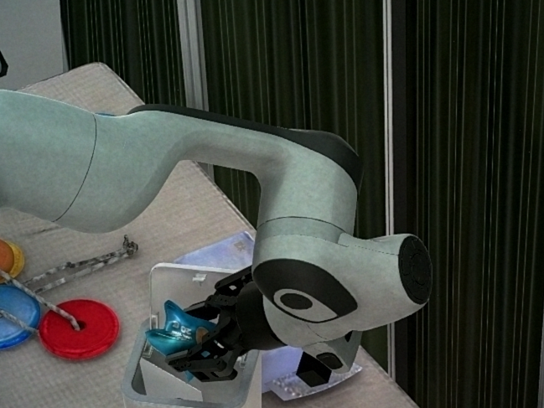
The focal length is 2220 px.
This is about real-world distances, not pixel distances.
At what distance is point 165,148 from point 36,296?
0.720 metres

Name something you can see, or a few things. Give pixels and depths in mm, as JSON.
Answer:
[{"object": "red disc", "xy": [60, 327], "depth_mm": 2744}]

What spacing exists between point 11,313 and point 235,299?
0.502 m

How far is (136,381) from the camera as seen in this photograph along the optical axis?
251.6cm

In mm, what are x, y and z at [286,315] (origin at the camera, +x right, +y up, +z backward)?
(14, -113, -2261)

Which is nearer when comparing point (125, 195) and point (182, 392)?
point (125, 195)

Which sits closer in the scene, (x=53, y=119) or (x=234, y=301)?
(x=53, y=119)

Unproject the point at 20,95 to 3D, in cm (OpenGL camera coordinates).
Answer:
(-23.0, 10.0, -204.4)

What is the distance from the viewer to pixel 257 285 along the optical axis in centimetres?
217.9

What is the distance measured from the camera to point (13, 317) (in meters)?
2.749

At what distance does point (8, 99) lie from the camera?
2.029 metres

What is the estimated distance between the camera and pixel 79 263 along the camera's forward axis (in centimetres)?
284.3

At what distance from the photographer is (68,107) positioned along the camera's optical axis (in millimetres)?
2059

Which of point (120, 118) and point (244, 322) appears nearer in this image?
point (120, 118)

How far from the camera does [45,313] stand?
276.4cm

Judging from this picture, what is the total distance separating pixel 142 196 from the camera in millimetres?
2070

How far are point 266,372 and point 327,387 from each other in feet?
0.253

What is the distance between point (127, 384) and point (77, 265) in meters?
0.418
